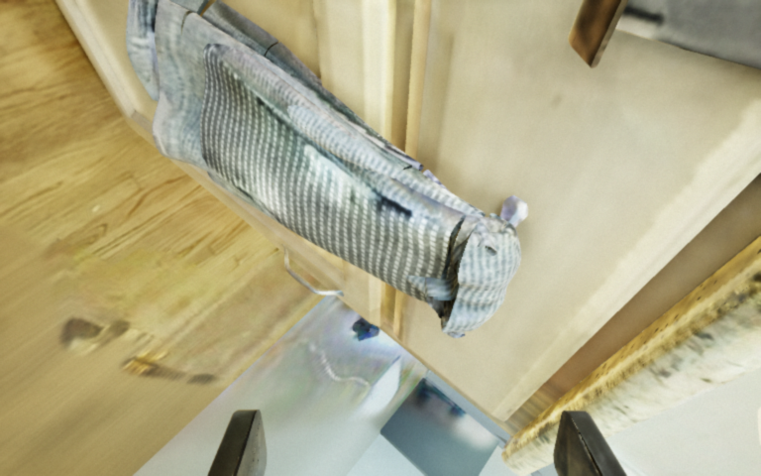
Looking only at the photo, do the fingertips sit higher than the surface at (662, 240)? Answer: No.
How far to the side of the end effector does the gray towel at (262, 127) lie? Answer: 87 mm left.
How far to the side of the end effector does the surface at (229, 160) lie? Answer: 121 mm left.
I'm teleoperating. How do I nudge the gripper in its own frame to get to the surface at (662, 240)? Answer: 112 mm right; 32 mm up; 59 mm forward.
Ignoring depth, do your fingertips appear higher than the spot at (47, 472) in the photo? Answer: Yes.
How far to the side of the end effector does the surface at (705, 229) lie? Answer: 126 mm right.
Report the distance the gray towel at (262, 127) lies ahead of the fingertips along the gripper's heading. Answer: 176 mm.
